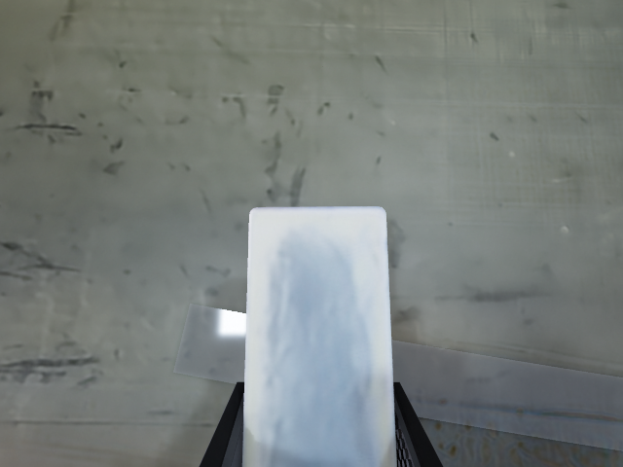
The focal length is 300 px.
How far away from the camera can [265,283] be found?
124 mm

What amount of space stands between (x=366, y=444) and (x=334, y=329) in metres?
0.044

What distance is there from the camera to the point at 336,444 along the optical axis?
0.377 ft

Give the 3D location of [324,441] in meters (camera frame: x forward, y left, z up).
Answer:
(0.115, -0.005, -0.079)

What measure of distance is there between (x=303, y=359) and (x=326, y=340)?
0.012 meters

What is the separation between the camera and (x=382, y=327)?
122mm

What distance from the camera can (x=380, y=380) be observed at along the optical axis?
118 mm

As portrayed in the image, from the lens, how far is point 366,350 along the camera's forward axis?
0.394 feet

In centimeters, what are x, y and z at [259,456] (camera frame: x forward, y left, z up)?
(11.4, 2.0, -8.5)

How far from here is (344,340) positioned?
12.1 centimetres

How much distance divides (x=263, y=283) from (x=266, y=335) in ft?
0.067

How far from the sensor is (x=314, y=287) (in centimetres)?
12.4

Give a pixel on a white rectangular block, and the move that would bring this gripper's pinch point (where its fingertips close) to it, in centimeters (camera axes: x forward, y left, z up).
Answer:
(295,405), offset (-2.7, 0.9, 1.0)

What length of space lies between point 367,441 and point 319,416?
2.0cm

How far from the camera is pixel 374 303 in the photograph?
4.84 inches
